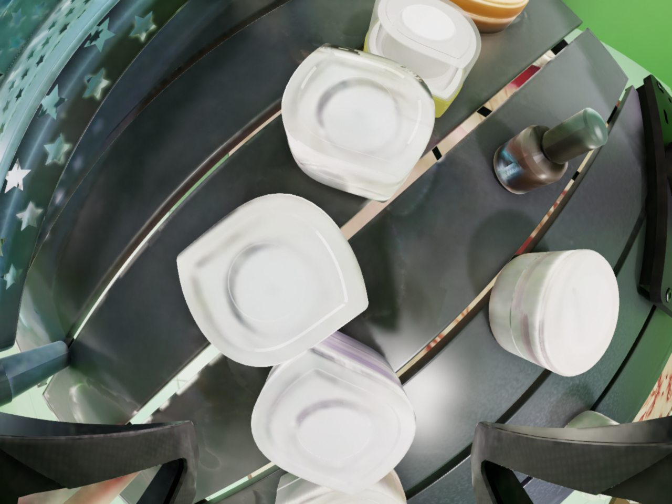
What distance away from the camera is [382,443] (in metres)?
0.081

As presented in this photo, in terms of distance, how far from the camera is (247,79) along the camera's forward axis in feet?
0.408

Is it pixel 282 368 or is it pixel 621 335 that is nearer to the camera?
pixel 282 368

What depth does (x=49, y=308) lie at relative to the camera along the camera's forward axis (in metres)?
0.118

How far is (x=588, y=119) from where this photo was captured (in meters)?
0.064

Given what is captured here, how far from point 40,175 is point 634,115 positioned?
369mm

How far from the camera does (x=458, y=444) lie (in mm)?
118

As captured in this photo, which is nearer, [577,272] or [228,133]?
[577,272]

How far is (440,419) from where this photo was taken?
0.390 ft

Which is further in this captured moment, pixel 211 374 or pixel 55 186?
pixel 211 374

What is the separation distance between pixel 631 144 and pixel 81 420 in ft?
1.404

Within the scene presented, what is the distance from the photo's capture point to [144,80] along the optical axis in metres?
0.124

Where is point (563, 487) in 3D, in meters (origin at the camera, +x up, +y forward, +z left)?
(-0.173, 0.117, -0.166)

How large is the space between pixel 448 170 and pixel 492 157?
2.7 cm

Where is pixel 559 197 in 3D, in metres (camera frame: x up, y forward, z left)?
(0.149, 0.630, -0.611)

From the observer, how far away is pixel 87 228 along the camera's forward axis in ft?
0.395

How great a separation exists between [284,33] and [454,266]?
14.7cm

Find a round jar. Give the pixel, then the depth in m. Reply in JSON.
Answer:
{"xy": [504, 287], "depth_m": 0.110}
